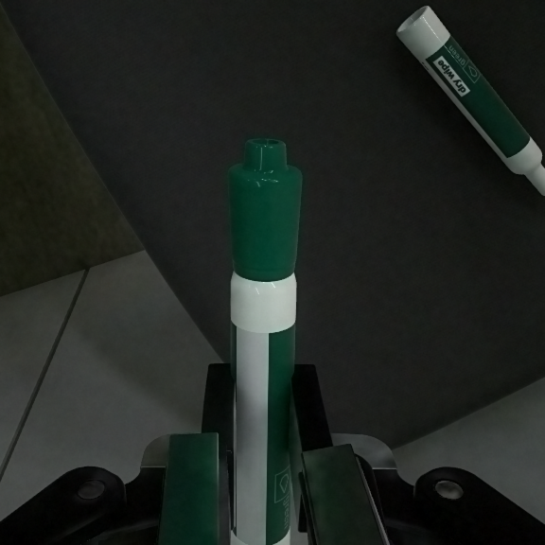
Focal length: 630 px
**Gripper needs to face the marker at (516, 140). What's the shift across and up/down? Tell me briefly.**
12.3 cm right and 3.9 cm up, then it's aligned.

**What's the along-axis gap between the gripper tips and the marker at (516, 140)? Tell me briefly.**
15.5 cm in the pointing direction.

